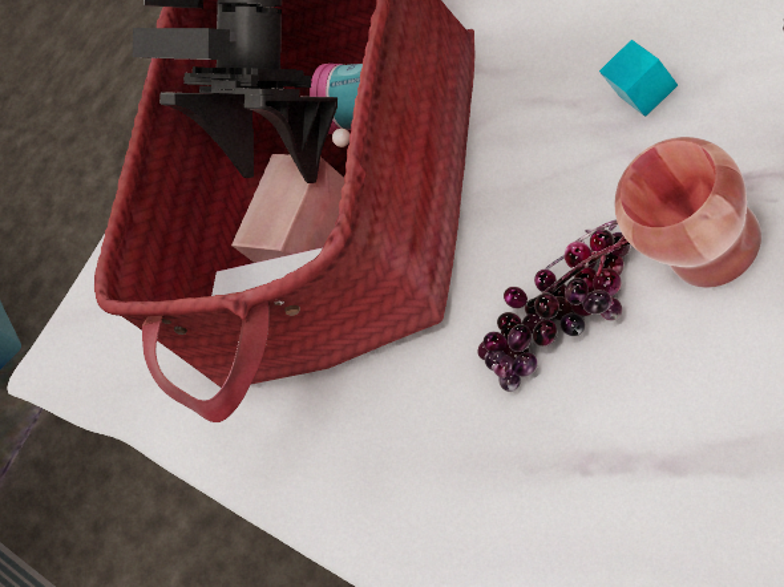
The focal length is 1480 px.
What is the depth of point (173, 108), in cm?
132.5
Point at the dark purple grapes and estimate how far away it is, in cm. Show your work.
Location: (508, 352)
Endpoints: (484, 359), (622, 259)
Size in the image = sqrt((622 - 484)^2 + (359 - 259)^2) = 170 px
True size: about 13.6 cm
Distance from the camera = focal length * true size / size in the image = 1480 * 13.6 / 170 = 118.4 cm
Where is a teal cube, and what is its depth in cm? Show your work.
Location: (623, 69)
Endpoints: (616, 54), (662, 100)
Size in the image = sqrt((662 - 616)^2 + (100 - 54)^2) = 65 px
True size: about 5.5 cm
Distance from the camera = focal length * true size / size in the image = 1480 * 5.5 / 65 = 125.2 cm
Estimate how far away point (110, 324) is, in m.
1.480
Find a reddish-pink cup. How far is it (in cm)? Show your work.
Location: (685, 198)
Endpoints: (628, 166), (758, 251)
Size in the image = sqrt((758 - 628)^2 + (251 - 166)^2) = 155 px
True size: about 11.9 cm
Distance from the camera = focal length * true size / size in the image = 1480 * 11.9 / 155 = 113.6 cm
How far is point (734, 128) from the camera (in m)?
1.193
